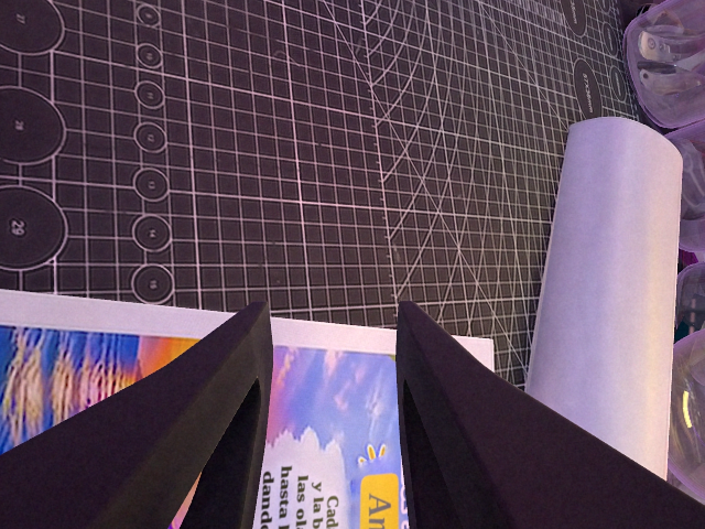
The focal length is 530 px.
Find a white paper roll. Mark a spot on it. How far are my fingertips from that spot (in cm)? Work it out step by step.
Where the fingertips would meet: at (334, 328), depth ~ 10.2 cm
White paper roll: at (630, 257), depth ~ 31.6 cm
Ahead = object depth - fingertip depth = 31.6 - 10.2 = 21.4 cm
Right of the fingertips ~ 17.0 cm
Down from the fingertips ~ -1.7 cm
Straight-line distance = sqrt(ahead**2 + right**2 + down**2) = sqrt(21.4**2 + 17.0**2 + (-1.7)**2) = 27.4 cm
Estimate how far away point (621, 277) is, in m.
0.310
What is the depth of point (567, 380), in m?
0.293
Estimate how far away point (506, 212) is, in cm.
32.8
